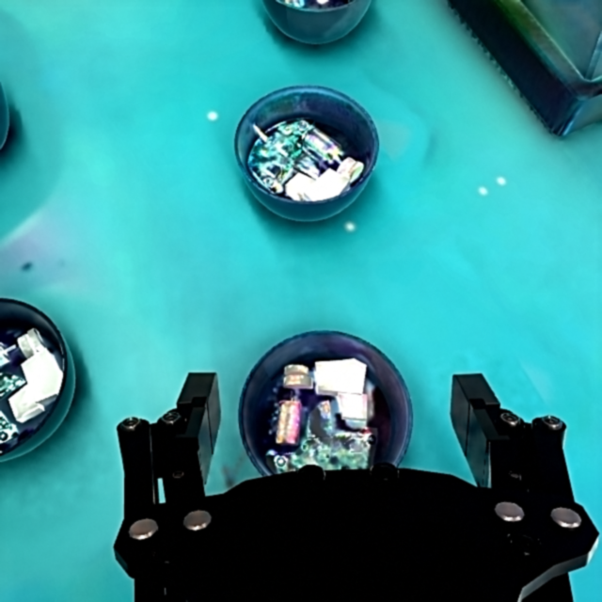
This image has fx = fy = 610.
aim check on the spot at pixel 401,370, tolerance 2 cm no
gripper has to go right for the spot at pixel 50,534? no
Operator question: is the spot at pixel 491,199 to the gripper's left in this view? no
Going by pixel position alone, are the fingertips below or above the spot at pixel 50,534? In the image, the fingertips are above the spot at pixel 50,534.
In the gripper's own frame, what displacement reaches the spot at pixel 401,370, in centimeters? Go 3 cm right, 3 cm down and 7 cm forward.
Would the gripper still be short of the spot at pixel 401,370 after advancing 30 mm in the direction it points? yes
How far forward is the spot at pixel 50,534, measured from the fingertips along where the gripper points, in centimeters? It's 2 cm.
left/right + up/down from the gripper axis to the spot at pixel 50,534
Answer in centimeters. To center the spot at pixel 50,534 on the tool axis, the gripper moves 11 cm left and 7 cm down.
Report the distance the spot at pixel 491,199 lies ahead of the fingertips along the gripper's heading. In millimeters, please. 124 mm forward.
